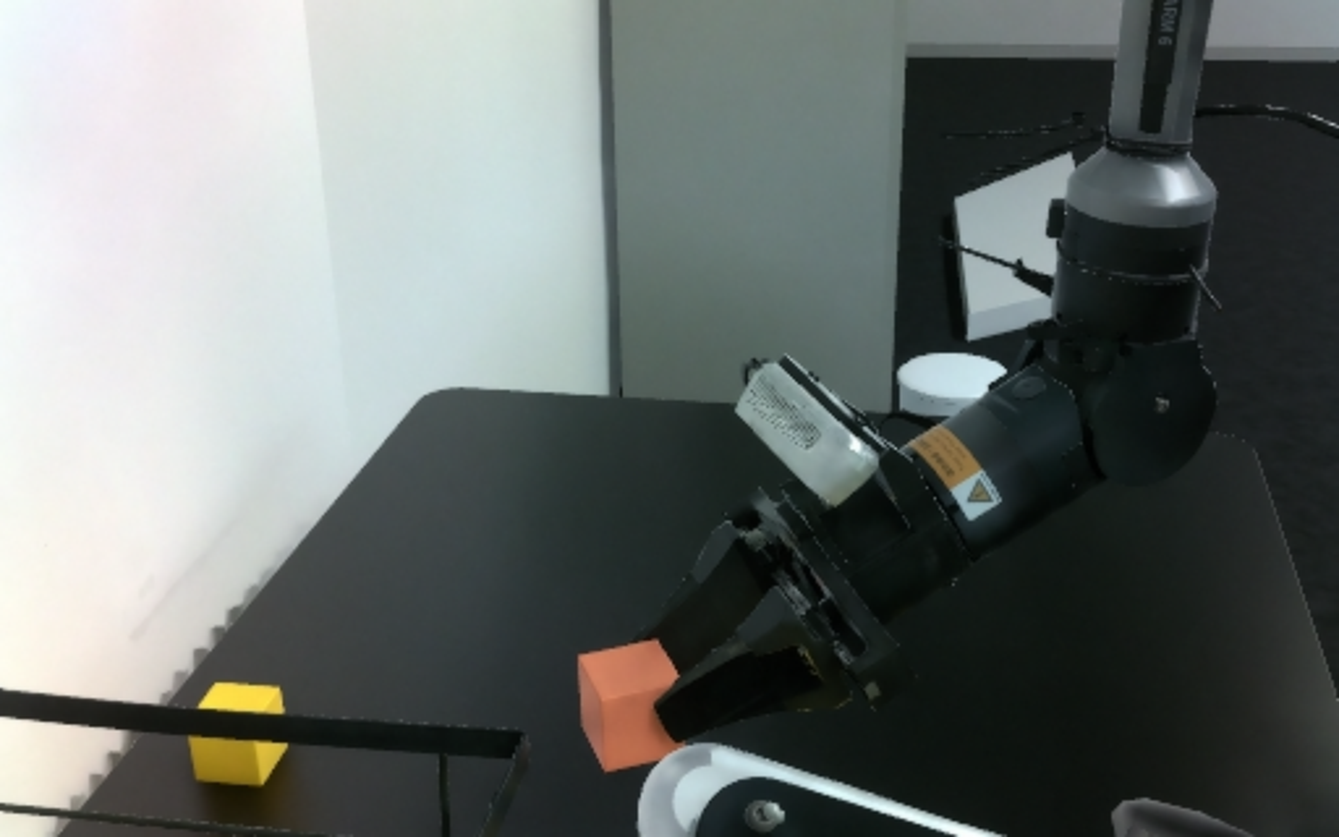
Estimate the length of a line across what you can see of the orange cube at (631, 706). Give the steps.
Real size ≈ 4.8 cm
Opposite edges: (619, 647), (644, 763)
Size in the image = sqrt((644 - 619)^2 + (763 - 647)^2) = 119 px
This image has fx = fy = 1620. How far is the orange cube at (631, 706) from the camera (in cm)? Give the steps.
Depth = focal length * real size / size in the image = 1620 * 4.8 / 119 = 65.3 cm
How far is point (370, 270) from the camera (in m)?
1.436
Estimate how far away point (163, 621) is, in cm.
104.2
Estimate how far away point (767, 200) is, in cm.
256.3
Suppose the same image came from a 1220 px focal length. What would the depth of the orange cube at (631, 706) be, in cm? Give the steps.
Depth = focal length * real size / size in the image = 1220 * 4.8 / 119 = 49.2 cm
